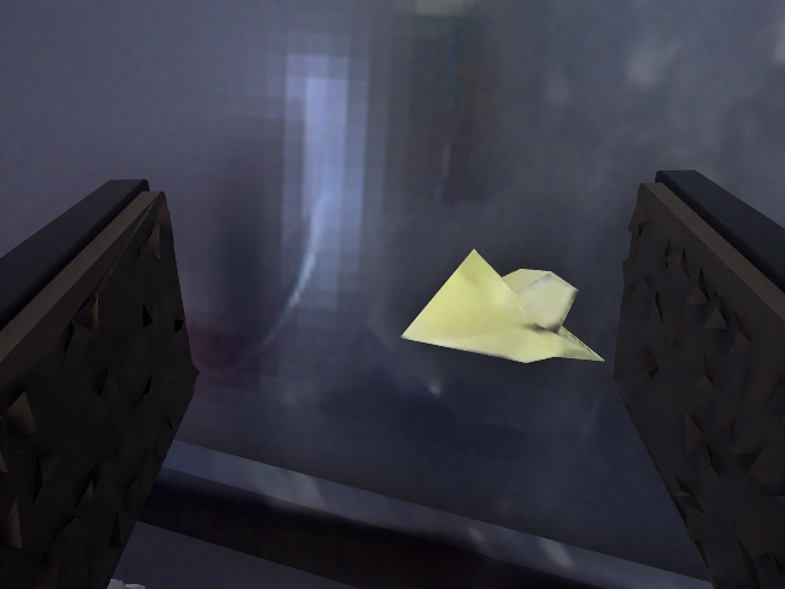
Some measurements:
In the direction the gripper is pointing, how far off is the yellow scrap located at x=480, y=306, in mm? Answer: around 21 mm
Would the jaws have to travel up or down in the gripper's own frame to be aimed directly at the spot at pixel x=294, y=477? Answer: down
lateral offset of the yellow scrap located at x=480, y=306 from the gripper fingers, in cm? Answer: right by 1.1 cm
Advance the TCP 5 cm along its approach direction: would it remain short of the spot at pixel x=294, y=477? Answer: no
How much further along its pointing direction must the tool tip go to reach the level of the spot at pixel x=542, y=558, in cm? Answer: around 0.9 cm
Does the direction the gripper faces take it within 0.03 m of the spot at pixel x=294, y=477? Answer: no
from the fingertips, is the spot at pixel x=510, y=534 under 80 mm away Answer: yes
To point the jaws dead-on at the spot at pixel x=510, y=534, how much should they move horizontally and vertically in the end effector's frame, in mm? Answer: right by 17 mm, down by 49 mm
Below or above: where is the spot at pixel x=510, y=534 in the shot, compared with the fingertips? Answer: below
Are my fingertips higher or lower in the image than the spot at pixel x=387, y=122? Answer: lower
